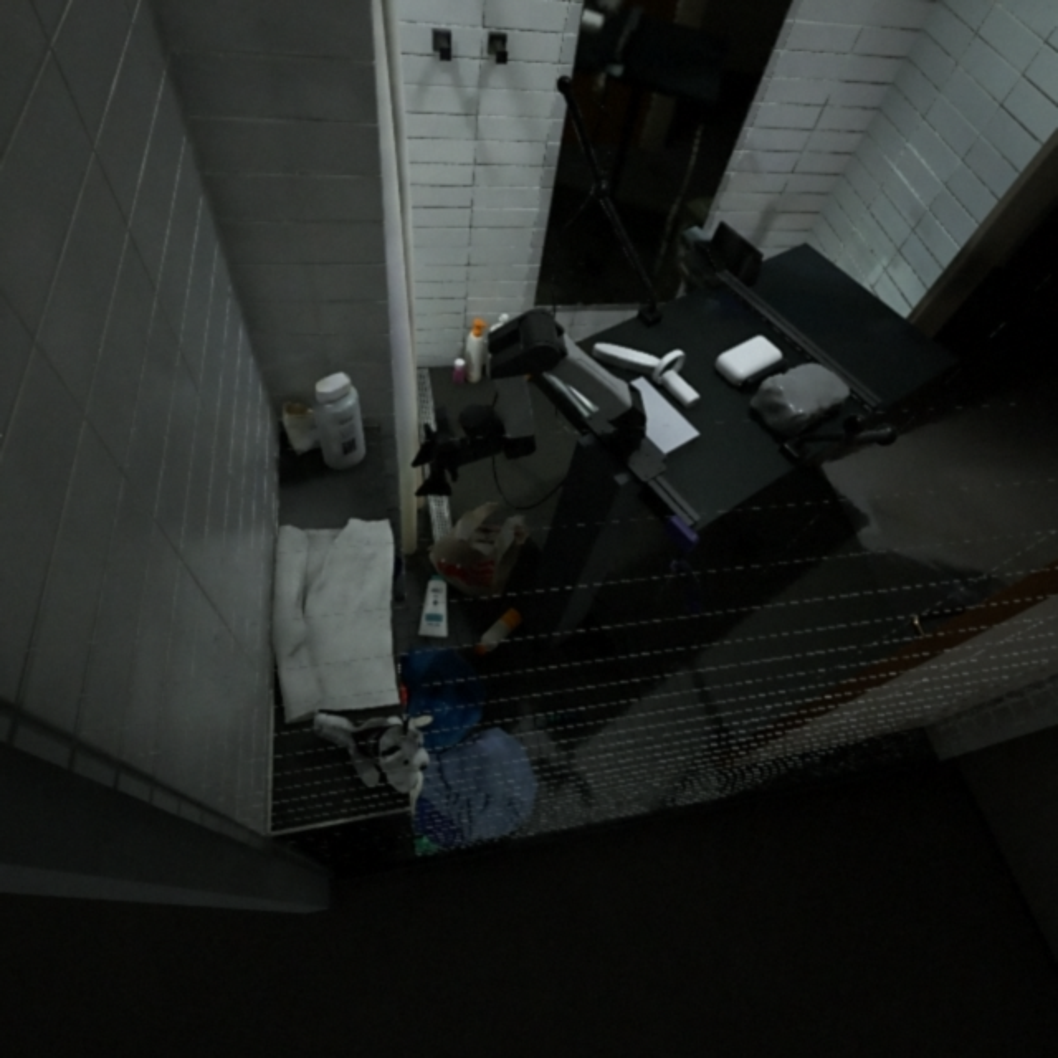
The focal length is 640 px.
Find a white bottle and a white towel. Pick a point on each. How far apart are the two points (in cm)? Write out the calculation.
White bottle: at (338, 424), depth ~ 121.3 cm
White towel: at (333, 592), depth ~ 116.4 cm
Offset in the image plane ~ 31.4 cm
Depth offset = 121.3 - 116.4 = 4.9 cm
Straight-line distance = sqrt(offset in the image plane**2 + depth offset**2) = sqrt(31.4**2 + 4.9**2) = 31.8 cm
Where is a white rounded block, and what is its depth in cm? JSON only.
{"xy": [749, 366], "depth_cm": 161.4}
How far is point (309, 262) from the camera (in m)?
1.044
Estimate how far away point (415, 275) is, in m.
2.361
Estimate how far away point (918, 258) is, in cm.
204.7
